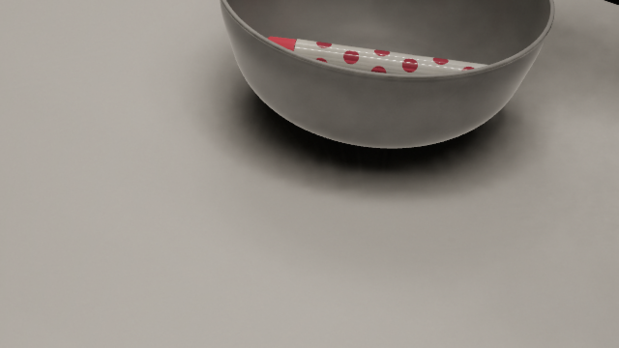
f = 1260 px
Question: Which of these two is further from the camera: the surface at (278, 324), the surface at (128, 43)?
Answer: surface at (128, 43)

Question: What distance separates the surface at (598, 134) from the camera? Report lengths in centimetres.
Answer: 66.5

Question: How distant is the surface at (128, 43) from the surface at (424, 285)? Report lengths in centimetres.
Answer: 24.2

